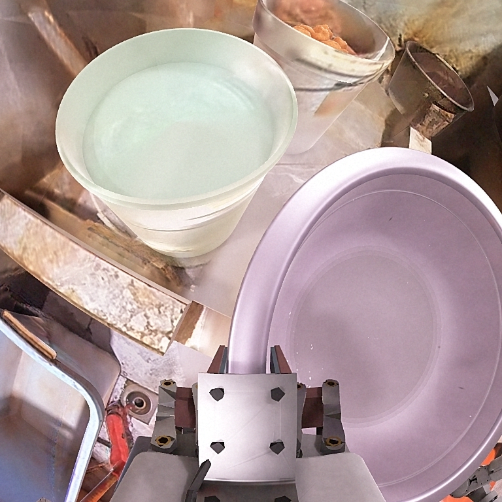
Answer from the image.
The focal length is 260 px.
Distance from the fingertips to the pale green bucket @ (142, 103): thirty-five centimetres.
